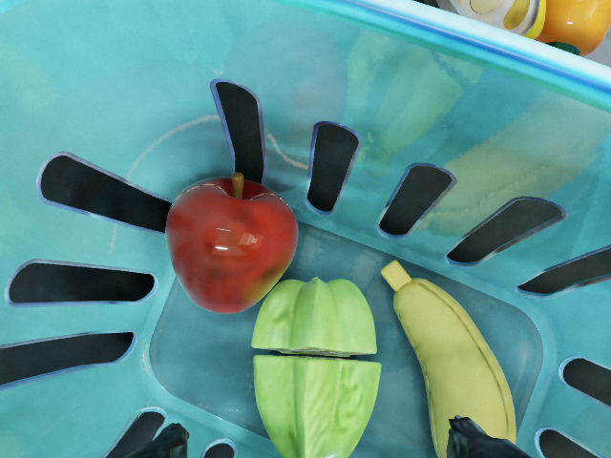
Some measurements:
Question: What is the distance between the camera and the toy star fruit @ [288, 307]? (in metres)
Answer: 0.186 metres

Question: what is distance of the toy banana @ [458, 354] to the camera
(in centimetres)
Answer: 18.0 centimetres

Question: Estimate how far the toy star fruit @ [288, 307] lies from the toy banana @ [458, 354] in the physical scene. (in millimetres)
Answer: 69 millimetres

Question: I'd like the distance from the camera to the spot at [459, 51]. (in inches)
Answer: 3.5 inches

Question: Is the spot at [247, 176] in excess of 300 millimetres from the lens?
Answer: nope

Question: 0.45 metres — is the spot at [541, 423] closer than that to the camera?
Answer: yep

